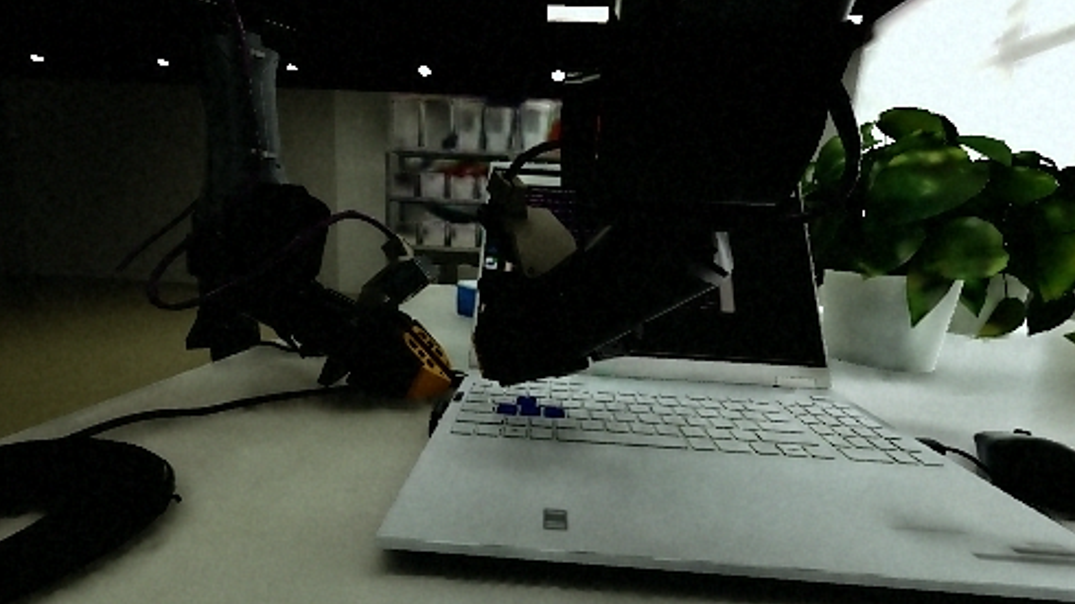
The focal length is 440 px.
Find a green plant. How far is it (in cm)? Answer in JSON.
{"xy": [918, 182], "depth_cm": 48.4}
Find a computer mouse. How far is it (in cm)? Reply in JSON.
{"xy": [1058, 489], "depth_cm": 27.5}
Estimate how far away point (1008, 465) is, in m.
0.293
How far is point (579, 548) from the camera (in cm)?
20.0
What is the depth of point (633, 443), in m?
0.297
